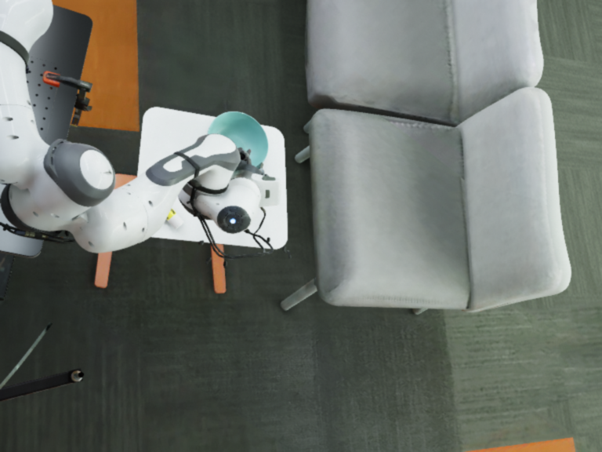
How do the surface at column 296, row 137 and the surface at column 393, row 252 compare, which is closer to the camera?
The surface at column 393, row 252.

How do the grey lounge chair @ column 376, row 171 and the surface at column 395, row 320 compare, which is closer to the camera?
The grey lounge chair @ column 376, row 171.

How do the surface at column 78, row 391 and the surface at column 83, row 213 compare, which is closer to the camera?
The surface at column 83, row 213.

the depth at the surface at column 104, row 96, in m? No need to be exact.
2.4 m.

